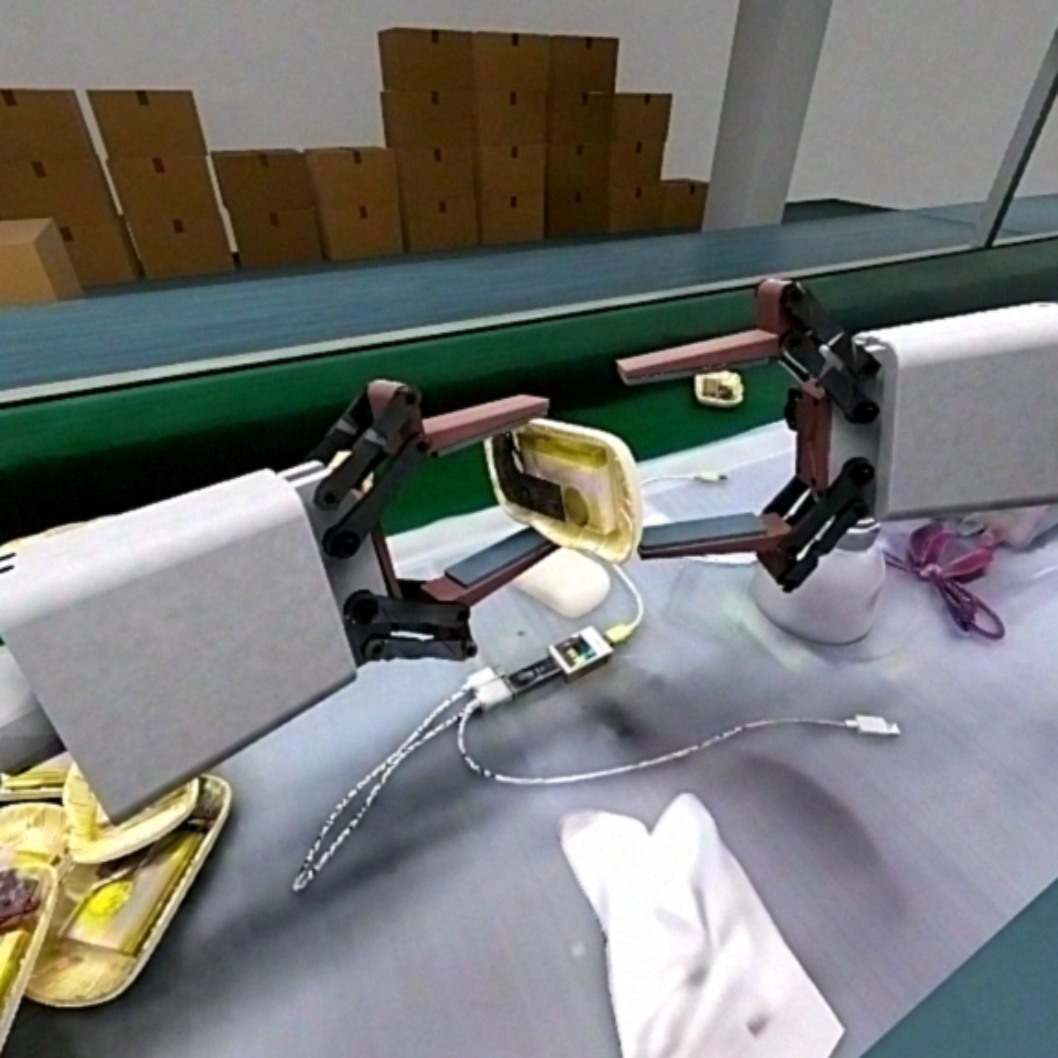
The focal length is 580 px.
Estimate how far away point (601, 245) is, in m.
1.519
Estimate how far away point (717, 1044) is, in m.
0.242
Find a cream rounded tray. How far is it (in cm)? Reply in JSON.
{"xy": [551, 469], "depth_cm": 26.1}
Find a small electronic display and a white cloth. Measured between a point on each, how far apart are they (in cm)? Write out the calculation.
Small electronic display: at (495, 689), depth ~ 37.9 cm
White cloth: at (684, 970), depth ~ 26.5 cm
Offset in the image plane ~ 12.5 cm
Depth offset = 37.9 - 26.5 = 11.4 cm
Distance = sqrt(offset in the image plane**2 + depth offset**2) = sqrt(12.5**2 + 11.4**2) = 16.9 cm
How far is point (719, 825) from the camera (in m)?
0.320
